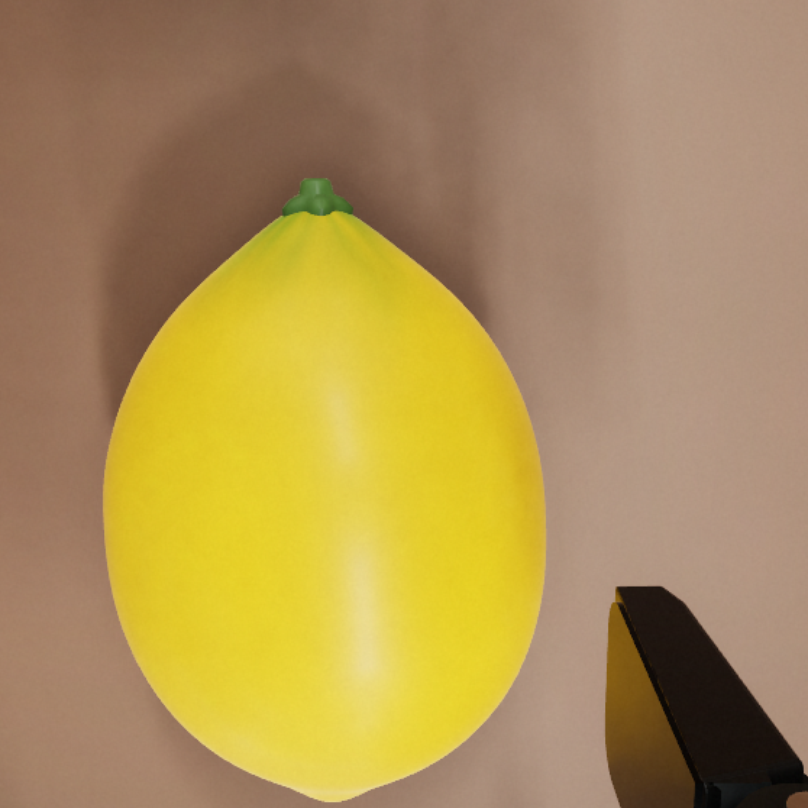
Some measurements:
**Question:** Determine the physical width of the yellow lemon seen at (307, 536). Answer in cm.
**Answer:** 6.9 cm

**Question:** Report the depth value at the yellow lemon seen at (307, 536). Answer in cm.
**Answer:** 16.8 cm

